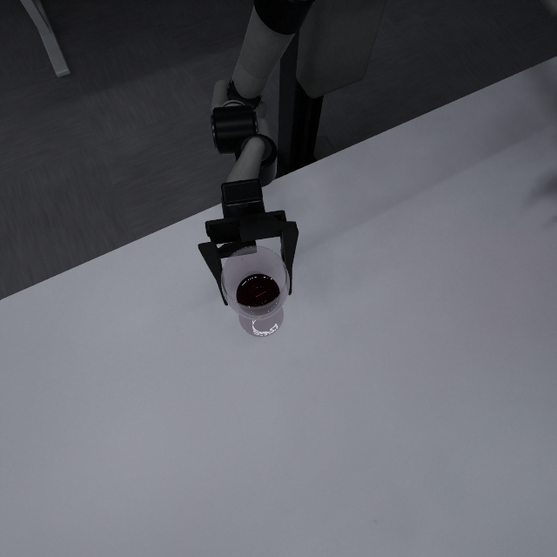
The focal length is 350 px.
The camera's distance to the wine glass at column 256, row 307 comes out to 37.3 centimeters.
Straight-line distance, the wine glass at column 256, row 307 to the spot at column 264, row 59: 49.0 centimeters.
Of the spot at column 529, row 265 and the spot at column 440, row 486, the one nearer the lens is the spot at column 440, row 486.
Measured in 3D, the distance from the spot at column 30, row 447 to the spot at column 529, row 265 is 93.9 centimeters.
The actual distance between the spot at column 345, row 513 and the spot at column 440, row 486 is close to 15.6 centimeters.
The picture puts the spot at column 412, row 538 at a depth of 51.9 centimeters.
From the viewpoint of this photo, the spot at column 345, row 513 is 52.8 centimeters away.
